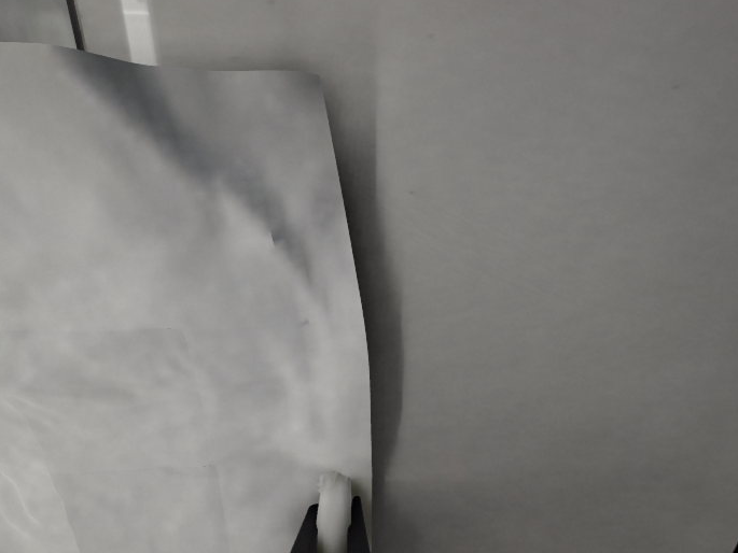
Taking depth into account, the spot at (297, 479) and the spot at (33, 329) are 7.2 cm apart.
Taking depth into account, the spot at (365, 199) and the spot at (194, 267) are 4.1 cm apart.
Taking depth into account, the spot at (161, 307) and the spot at (83, 24) are 6.1 cm apart.
